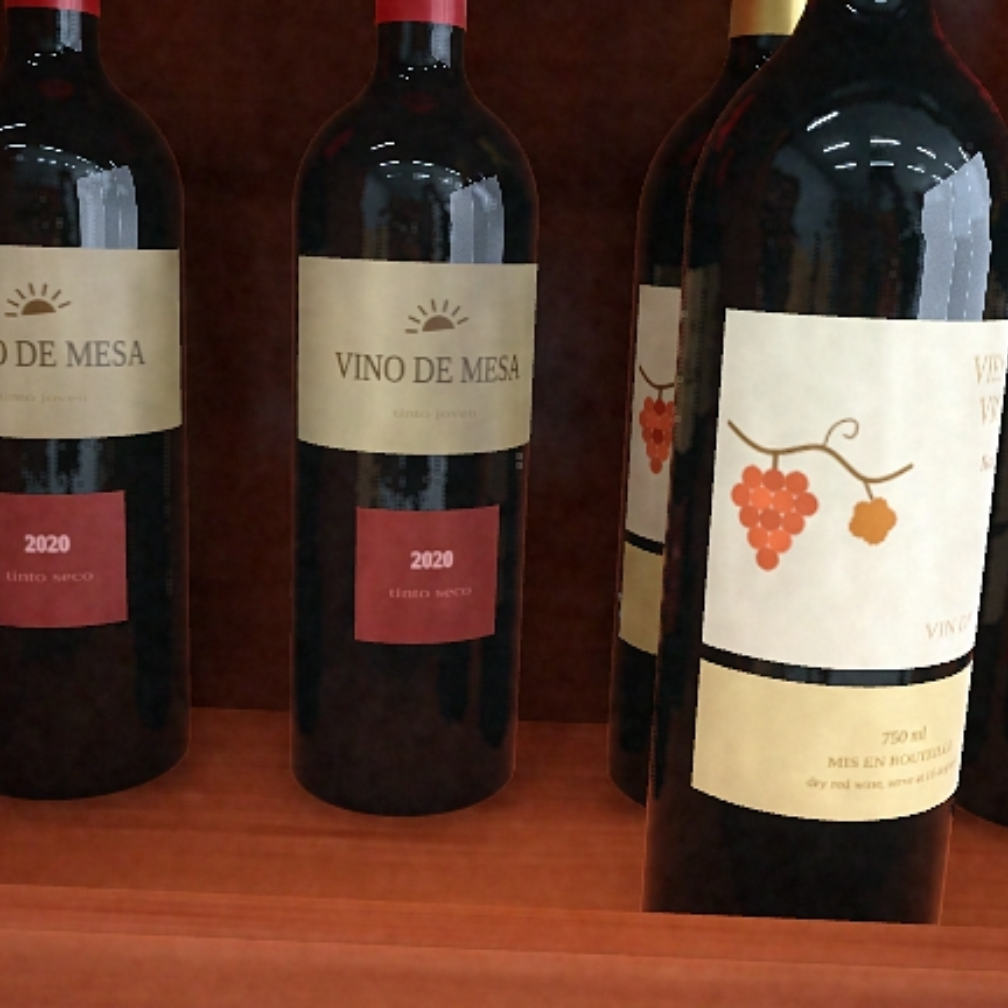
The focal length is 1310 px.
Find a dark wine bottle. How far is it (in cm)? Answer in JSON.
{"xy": [397, 687], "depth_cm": 38.6}
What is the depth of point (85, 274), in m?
0.368
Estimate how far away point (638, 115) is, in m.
0.437
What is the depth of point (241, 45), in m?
0.434
